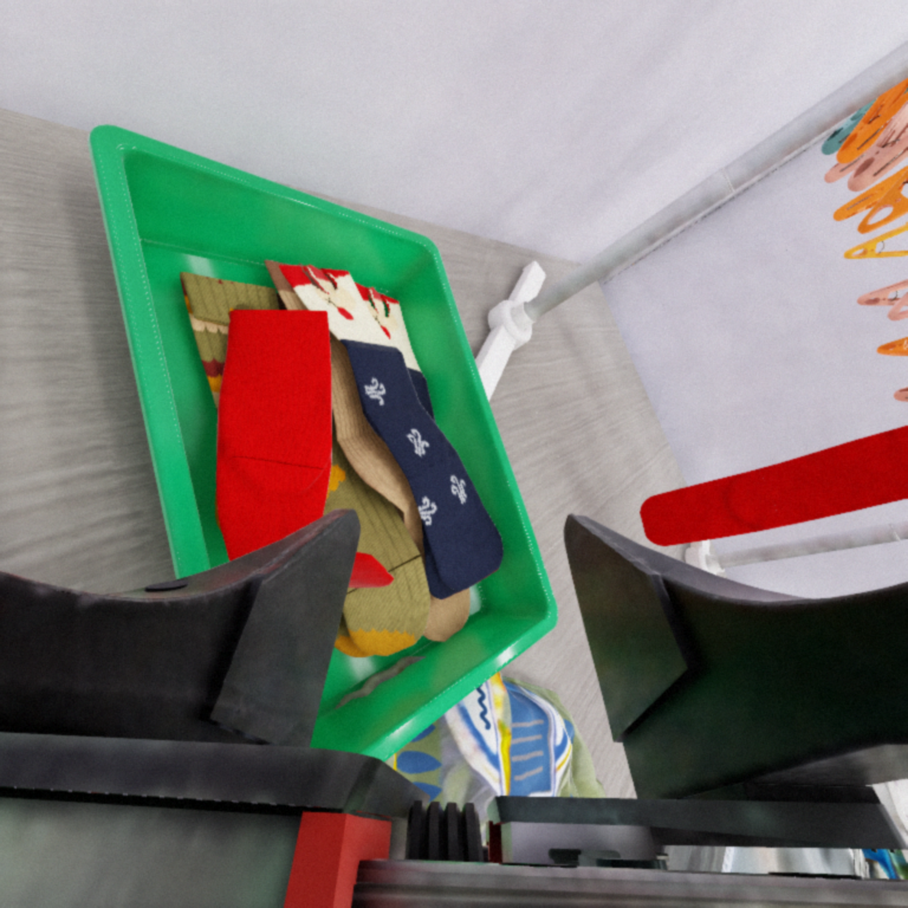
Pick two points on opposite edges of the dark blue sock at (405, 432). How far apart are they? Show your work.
Real size ≈ 28.8 cm
Opposite edges: (321, 269), (482, 580)
Size in pixels = sqrt((482 - 321)^2 + (580 - 269)^2) = 350 px
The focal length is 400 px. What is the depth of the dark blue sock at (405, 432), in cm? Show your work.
Distance from the camera = focal length * real size / size in pixels = 400 * 28.8 / 350 = 32.9 cm
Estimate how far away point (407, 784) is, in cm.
4.0
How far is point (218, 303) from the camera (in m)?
0.266
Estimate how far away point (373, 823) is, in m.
0.031
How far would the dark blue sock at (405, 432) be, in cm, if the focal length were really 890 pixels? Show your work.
Distance from the camera = focal length * real size / size in pixels = 890 * 28.8 / 350 = 73.2 cm
